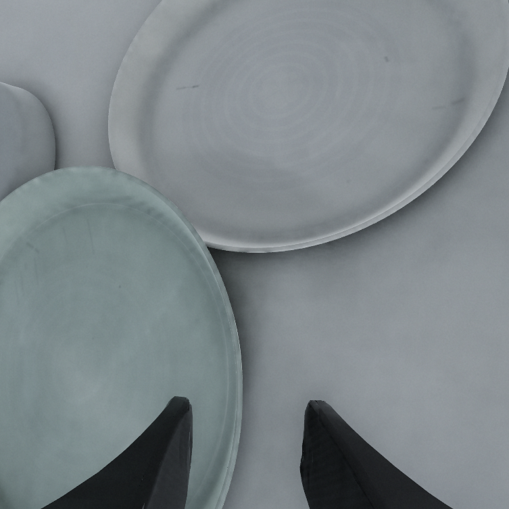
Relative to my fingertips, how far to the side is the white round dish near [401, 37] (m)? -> Right 0.073 m
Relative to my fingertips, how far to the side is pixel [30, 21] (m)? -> Left 0.175 m
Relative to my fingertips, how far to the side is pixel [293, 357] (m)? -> Right 0.021 m
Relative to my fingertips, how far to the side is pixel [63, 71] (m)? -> Left 0.131 m
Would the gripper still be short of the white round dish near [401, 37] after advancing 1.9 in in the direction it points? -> Yes
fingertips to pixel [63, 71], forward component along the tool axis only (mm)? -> 189 mm
